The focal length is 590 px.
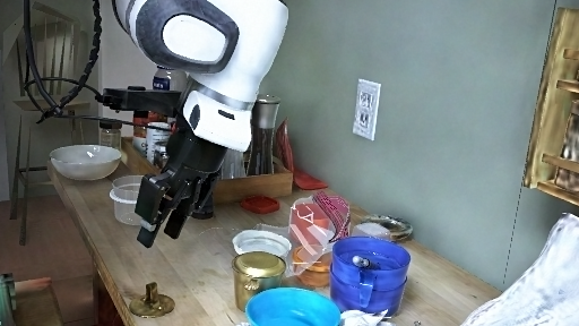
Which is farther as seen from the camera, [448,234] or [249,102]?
[448,234]

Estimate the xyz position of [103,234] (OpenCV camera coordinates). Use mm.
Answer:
(-312, 120, 982)

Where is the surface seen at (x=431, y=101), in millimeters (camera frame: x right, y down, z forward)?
(246, -107, 1015)

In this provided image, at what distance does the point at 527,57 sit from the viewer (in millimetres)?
843

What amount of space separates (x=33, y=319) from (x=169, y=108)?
1.197 ft

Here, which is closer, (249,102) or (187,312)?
(249,102)

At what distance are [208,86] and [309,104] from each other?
684 millimetres

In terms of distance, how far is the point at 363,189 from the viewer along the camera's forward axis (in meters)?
1.20

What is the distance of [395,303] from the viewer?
789mm

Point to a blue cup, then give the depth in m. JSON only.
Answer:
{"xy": [391, 257], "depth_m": 0.848}

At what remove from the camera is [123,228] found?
3.329 ft

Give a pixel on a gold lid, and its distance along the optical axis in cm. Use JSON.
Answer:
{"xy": [152, 303], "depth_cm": 78.2}

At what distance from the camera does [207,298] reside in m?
0.81

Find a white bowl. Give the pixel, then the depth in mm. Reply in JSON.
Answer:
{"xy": [95, 168], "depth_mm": 1182}

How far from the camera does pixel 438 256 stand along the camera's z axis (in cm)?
100.4

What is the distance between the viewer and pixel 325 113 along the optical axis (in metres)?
1.30

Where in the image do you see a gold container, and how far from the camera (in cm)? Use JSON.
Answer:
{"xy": [251, 271], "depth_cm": 75.9}

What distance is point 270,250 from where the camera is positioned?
964 millimetres

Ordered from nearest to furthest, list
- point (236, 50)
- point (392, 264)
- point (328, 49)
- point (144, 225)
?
point (236, 50)
point (144, 225)
point (392, 264)
point (328, 49)

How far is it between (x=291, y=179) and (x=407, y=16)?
403 millimetres

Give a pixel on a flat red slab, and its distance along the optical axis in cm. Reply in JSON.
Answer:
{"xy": [316, 183], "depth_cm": 131.3}

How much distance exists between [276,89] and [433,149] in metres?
0.56
